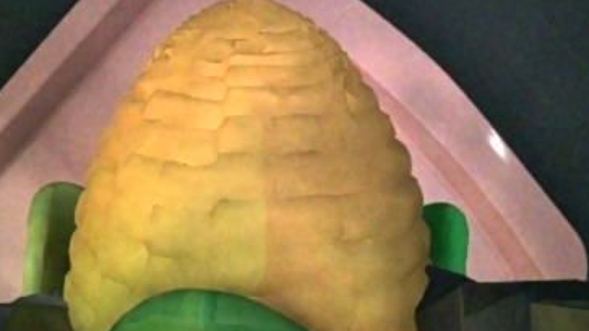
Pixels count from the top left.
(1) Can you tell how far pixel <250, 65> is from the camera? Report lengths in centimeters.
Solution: About 7.0 cm.
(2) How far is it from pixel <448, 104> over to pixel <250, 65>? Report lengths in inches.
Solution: About 5.6 in apart.
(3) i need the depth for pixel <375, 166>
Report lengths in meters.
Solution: Around 0.072 m.
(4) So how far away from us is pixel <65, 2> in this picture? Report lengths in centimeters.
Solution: I'd estimate 21.3 cm.
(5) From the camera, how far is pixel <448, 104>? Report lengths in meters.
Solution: About 0.207 m from the camera.
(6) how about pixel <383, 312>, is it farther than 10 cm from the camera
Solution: nope
